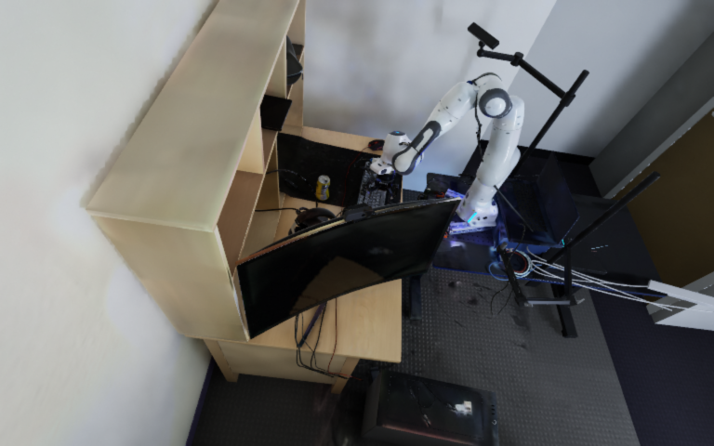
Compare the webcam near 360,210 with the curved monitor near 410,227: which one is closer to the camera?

webcam

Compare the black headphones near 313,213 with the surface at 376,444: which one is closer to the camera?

black headphones near 313,213

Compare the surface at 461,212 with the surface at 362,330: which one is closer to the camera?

surface at 362,330

